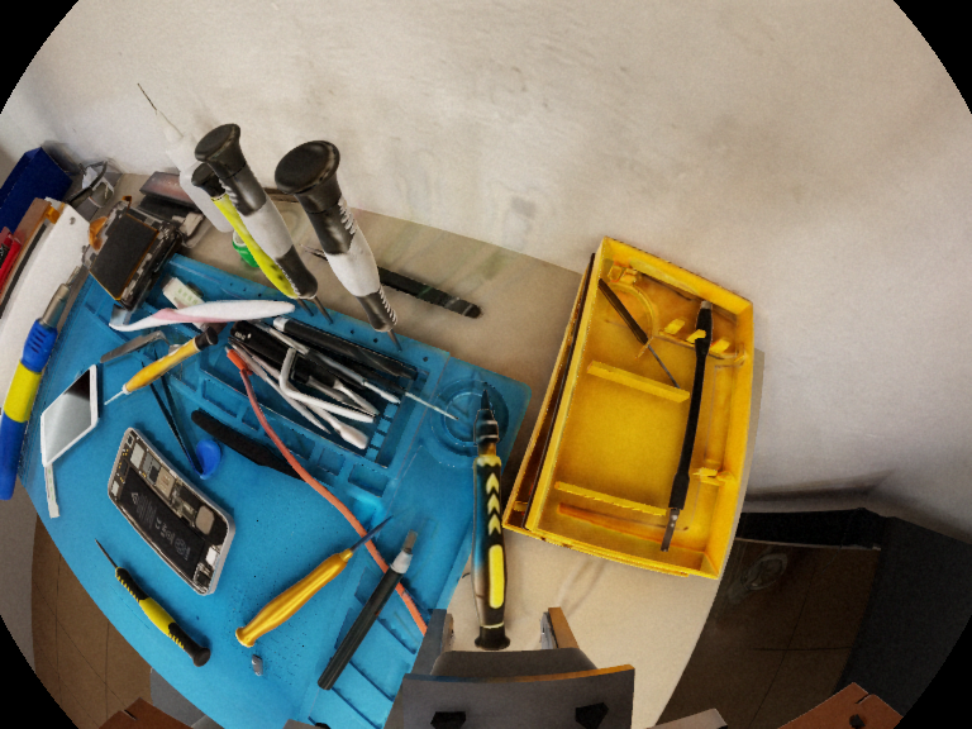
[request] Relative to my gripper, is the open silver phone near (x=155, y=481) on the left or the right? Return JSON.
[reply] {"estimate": "left"}
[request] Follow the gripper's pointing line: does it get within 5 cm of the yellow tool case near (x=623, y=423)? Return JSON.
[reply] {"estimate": false}
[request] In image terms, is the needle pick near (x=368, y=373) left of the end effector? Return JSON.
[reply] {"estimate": true}
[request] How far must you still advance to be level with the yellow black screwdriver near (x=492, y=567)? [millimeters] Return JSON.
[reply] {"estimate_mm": 44}
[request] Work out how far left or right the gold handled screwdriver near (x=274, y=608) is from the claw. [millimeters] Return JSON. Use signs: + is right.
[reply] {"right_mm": -114}
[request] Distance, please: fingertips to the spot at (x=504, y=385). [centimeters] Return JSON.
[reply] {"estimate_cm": 12.0}
